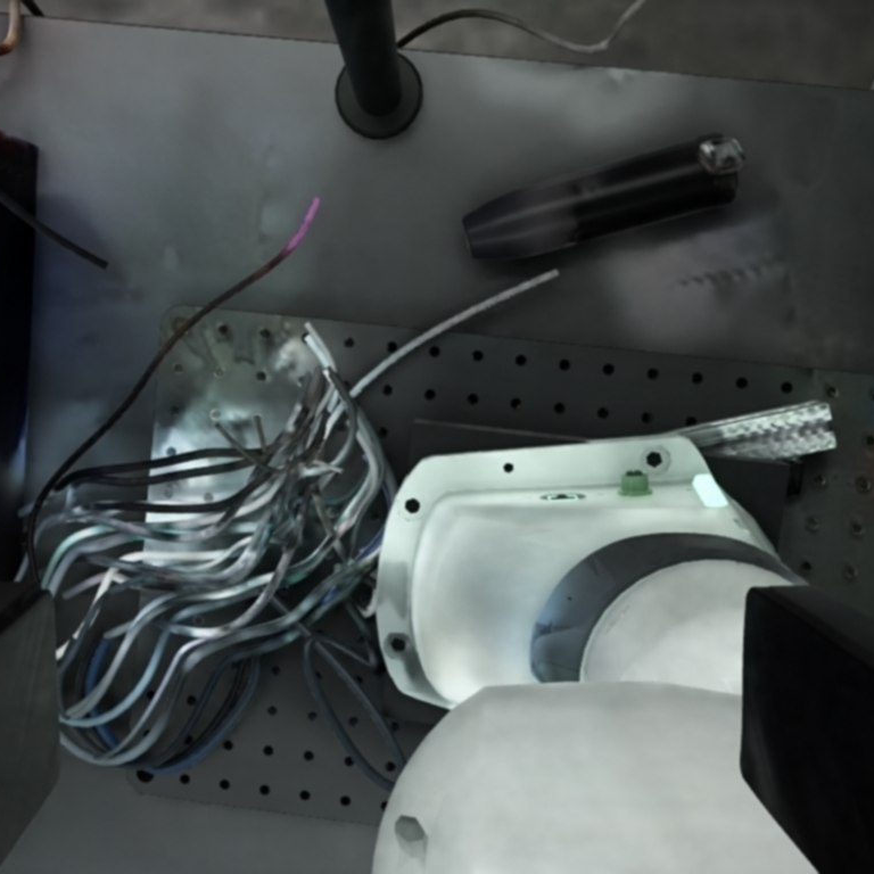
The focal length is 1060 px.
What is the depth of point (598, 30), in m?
1.37
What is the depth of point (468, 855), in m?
0.23
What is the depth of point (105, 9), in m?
1.43
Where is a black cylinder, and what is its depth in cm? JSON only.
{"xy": [545, 216], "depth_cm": 58.7}
